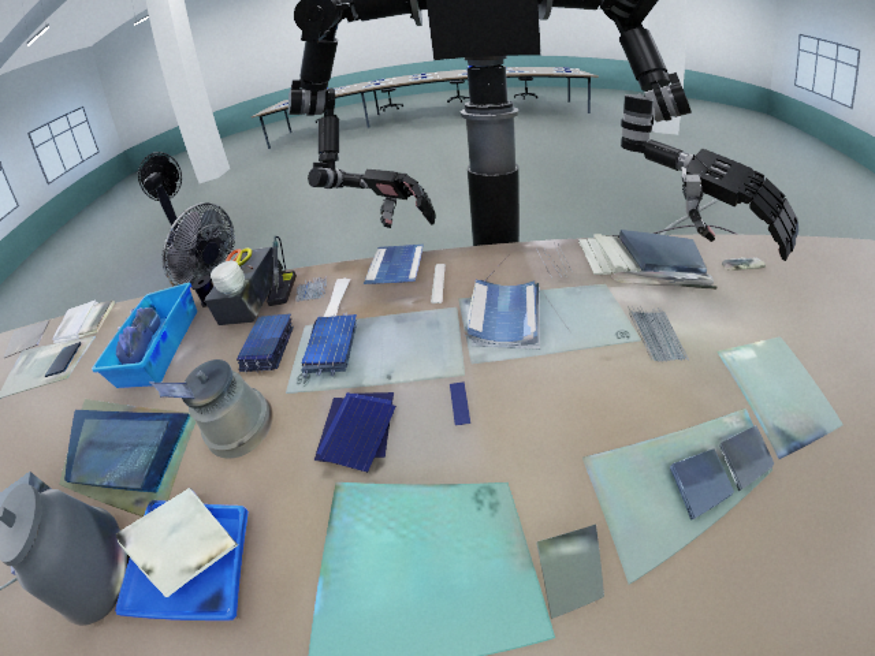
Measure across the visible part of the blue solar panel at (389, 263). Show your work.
Real span ~ 15.9 cm
Opposite edges: (369, 265), (419, 262)
Apparent span = sqrt((419 - 369)**2 + (265 - 262)**2) = 50 px
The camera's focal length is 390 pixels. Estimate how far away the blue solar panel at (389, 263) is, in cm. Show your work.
Depth = focal length * real span / apparent span = 390 * 15.9 / 50 = 124.0 cm
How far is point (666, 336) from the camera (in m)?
0.815
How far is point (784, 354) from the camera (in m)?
0.708
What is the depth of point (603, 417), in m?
0.690
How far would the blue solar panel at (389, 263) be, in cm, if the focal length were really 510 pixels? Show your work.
Depth = focal length * real span / apparent span = 510 * 15.9 / 50 = 162.2 cm
